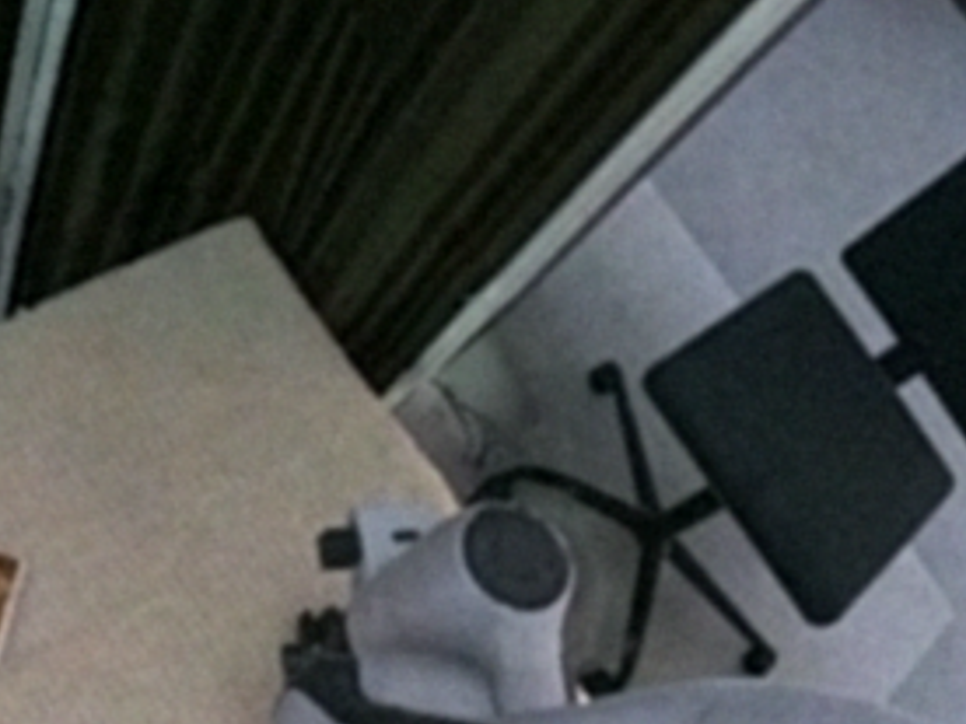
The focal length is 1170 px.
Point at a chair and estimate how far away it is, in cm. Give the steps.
Position in the image: (831, 473)
Edges: (750, 297), (913, 541)
Apparent span = √((913 - 750)² + (541 - 297)²) = 293 px
True span ≈ 43.4 cm
Depth = focal length × true span / apparent span = 1170 × 43.4 / 293 = 173.3 cm
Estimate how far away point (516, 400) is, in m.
2.008
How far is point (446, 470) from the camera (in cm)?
189.1
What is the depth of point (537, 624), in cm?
65.7
